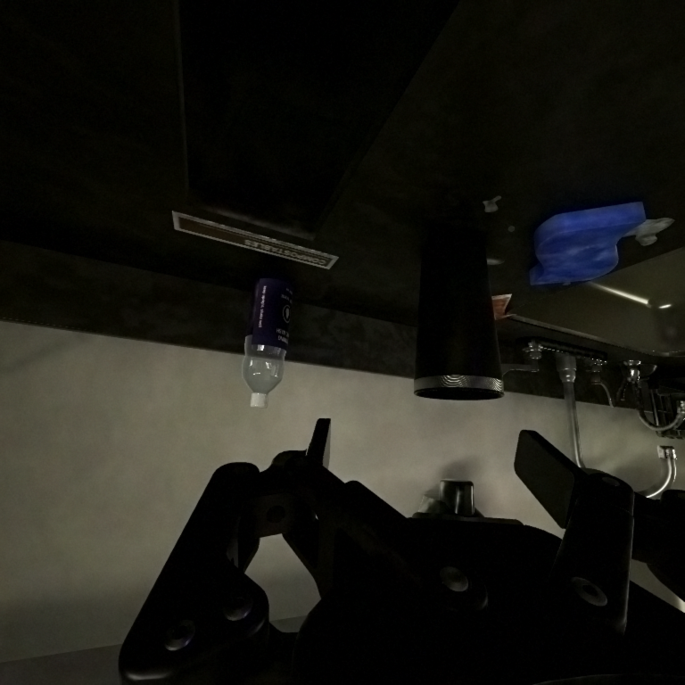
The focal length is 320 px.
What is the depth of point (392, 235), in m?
0.35
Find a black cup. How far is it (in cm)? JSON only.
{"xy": [470, 356], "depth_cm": 29.4}
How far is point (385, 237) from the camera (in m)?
0.35
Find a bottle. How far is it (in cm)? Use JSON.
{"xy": [258, 362], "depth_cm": 41.6}
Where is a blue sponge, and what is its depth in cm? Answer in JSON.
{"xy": [589, 243], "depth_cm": 30.4}
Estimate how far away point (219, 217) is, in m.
0.33
